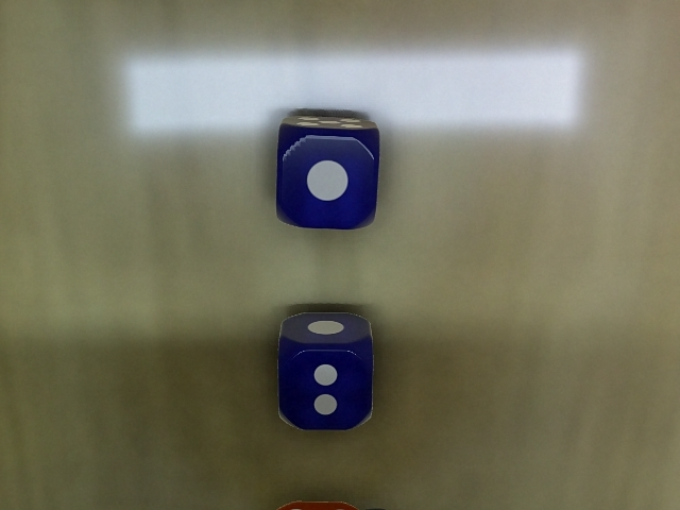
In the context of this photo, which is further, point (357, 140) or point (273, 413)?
point (273, 413)

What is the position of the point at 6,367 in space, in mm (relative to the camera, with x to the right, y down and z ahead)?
(-48, 16, 111)

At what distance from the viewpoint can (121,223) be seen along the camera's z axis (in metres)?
0.105

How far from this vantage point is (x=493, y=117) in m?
0.102

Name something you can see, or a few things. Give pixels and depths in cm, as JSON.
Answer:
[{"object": "blue die", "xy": [346, 183], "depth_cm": 9.2}]

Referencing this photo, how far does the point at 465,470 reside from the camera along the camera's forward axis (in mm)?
117

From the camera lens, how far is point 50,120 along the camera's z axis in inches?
3.99

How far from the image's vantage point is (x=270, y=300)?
0.109 m

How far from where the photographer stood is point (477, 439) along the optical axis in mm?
116

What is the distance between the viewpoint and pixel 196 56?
0.099 m

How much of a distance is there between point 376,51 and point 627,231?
0.042 m

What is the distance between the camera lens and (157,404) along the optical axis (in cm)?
11.3

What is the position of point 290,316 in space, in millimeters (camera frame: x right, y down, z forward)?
(-7, 9, 110)

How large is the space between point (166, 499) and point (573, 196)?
7.4 cm

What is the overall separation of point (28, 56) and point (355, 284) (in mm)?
52
